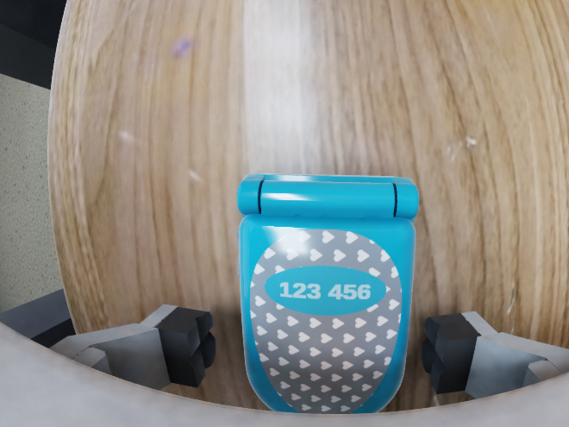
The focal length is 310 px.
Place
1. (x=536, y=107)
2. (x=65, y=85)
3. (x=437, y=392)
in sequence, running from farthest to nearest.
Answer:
(x=65, y=85), (x=536, y=107), (x=437, y=392)

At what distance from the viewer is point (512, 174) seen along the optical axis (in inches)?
3.63

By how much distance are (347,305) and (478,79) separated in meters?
0.091

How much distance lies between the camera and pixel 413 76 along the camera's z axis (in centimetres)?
9.5

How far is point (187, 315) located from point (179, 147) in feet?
0.198

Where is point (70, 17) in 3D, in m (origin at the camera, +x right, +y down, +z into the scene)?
(-0.120, -0.095, 0.116)

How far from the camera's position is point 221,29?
0.340 ft

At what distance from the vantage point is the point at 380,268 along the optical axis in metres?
0.076

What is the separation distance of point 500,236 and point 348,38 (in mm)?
93

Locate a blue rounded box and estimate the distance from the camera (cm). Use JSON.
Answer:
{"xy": [328, 348], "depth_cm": 7.9}

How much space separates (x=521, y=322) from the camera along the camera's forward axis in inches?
3.84

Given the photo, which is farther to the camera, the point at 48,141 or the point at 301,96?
the point at 48,141

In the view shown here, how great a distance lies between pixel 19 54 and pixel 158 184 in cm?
43.3

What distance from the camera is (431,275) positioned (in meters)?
0.102

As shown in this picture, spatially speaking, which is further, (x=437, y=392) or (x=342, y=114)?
(x=342, y=114)

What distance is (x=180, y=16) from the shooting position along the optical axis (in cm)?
10.6

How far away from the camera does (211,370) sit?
0.120 meters

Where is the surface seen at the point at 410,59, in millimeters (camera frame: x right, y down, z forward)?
(44, -54, 94)
